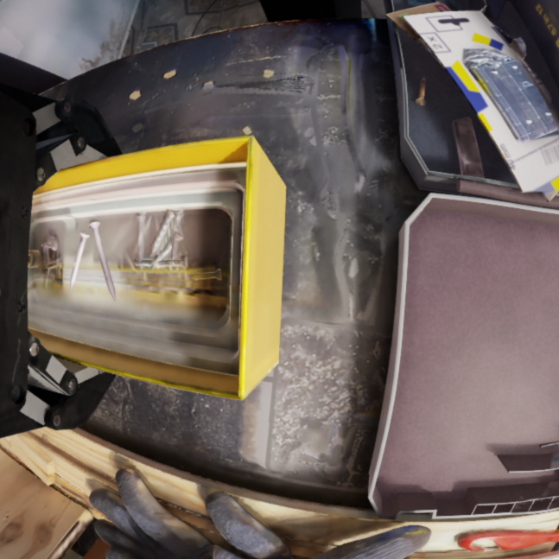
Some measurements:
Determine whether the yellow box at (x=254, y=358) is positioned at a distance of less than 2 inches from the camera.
No.

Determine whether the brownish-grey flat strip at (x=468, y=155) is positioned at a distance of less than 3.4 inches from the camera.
No.

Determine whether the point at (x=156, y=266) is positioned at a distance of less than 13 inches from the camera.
Yes.

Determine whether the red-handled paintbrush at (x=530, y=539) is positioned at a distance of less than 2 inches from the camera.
No.

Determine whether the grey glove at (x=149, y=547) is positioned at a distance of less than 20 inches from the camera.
Yes.

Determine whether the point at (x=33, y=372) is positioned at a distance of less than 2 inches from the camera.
No.

